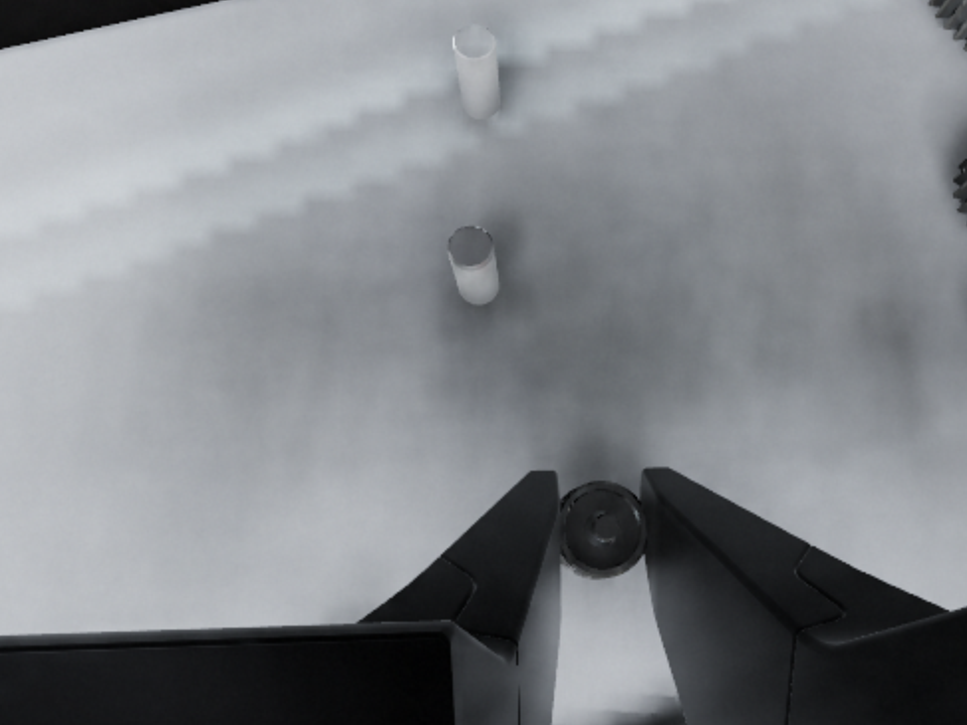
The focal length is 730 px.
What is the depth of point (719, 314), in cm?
13.9
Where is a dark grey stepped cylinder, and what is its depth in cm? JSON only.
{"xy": [604, 539], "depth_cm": 9.7}
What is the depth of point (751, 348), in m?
0.137
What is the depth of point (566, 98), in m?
0.150
